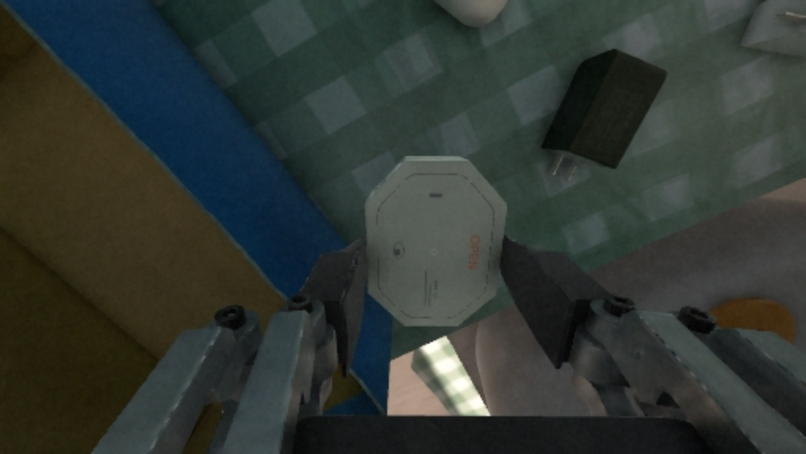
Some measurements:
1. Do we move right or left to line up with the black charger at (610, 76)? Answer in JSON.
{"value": "right"}
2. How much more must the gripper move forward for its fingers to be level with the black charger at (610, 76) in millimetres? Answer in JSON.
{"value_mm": 77}
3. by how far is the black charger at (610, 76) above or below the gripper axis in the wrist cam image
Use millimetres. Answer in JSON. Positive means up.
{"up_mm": 73}
